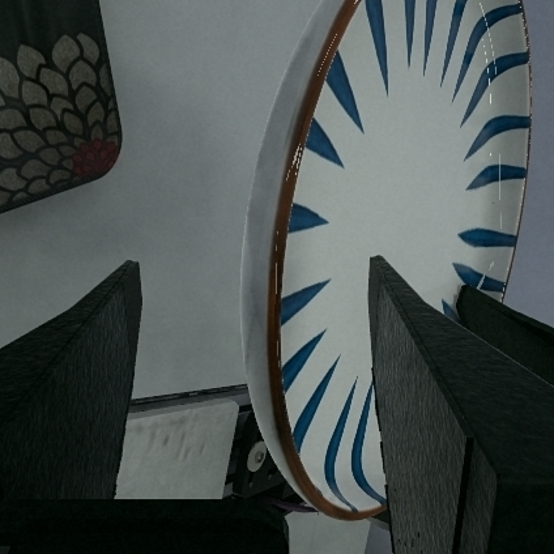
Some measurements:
Report the depth value at point (478, 426). Roughly is fine. Tell me briefly.
The photo places point (478, 426) at a depth of 8 cm.

What is the distance between the camera and point (489, 465)? Roughly is fine. Answer in a sentence.
Relative to the camera, point (489, 465) sits at a depth of 7 cm.

Tell me the distance from the viewpoint to point (254, 392). Roughly is fine. Tell me briefly.
Point (254, 392) is at a depth of 15 cm.

Not the pixel distance, the real one: how far is point (478, 426) from point (17, 454)? Roughly is fine. Answer in a sentence.
The segment joining point (478, 426) and point (17, 454) has a length of 6 cm.

I'd like to know how much farther point (143, 410) is than point (456, 435) from where the camera is. Roughly is fine. Tell me briefly.
Relative to point (456, 435), point (143, 410) is further back by 32 cm.

Distance of point (413, 4) from the lens? Roughly is fine. Tell me briefly.
The z-distance from the camera to point (413, 4) is 18 cm.

Is point (17, 454) less than 3.5 cm from the camera?
no

Next, the distance between point (413, 4) and point (456, 435). Roughly is fine. Tell me briefly.
Straight-line distance, point (413, 4) to point (456, 435): 15 cm.

